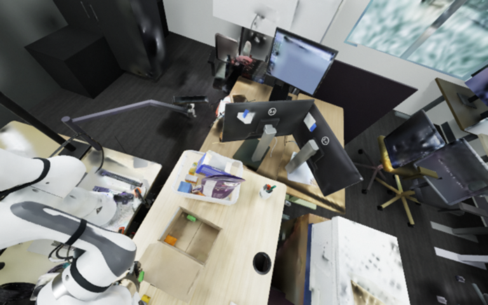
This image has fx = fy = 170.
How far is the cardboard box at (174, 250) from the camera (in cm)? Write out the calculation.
True size ≈ 22.8 cm
Opposite edges: (157, 242), (206, 265)
Size in pixels = √((206 − 157)² + (265 − 242)²) = 54 px
Distance = focal length × true size / size in pixels = 170 × 22.8 / 54 = 71.8 cm
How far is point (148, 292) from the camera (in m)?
0.702
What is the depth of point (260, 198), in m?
0.984
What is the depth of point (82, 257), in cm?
37.1
